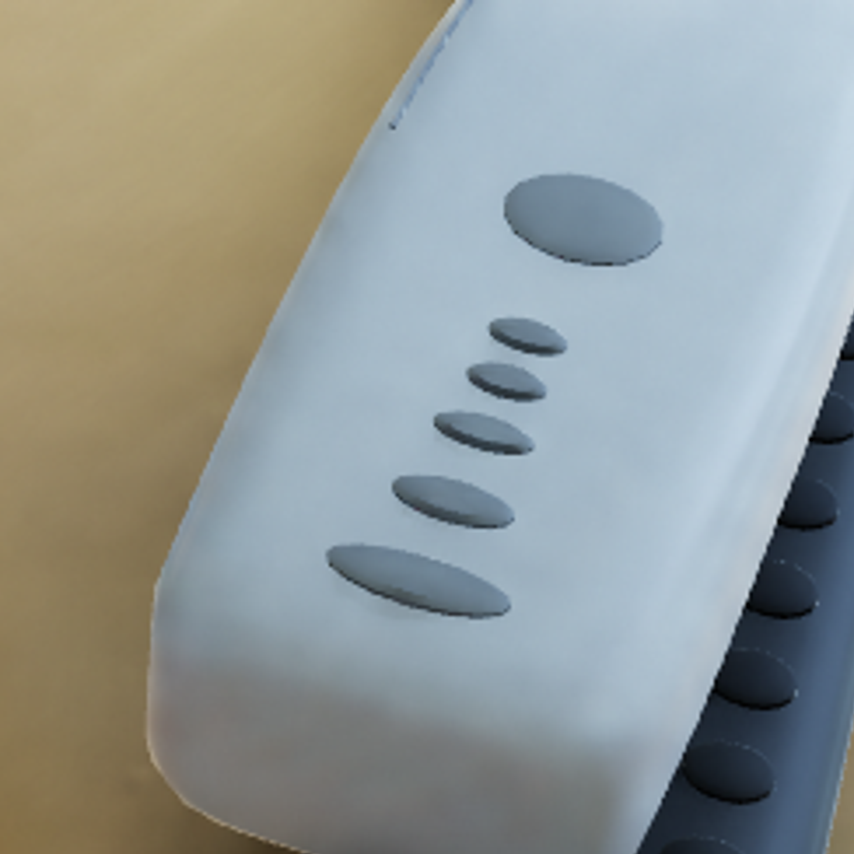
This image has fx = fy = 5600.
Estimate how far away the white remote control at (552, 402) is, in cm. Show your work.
Physical span ≈ 5.2 cm
Edges: (283, 298), (787, 494)
Span in pixels = √((787 - 283)² + (494 - 298)²) = 541 px
Depth = focal length × physical span / span in pixels = 5600 × 5.2 / 541 = 53.8 cm
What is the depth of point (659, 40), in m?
0.562
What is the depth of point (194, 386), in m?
0.610
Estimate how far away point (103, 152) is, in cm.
63.4
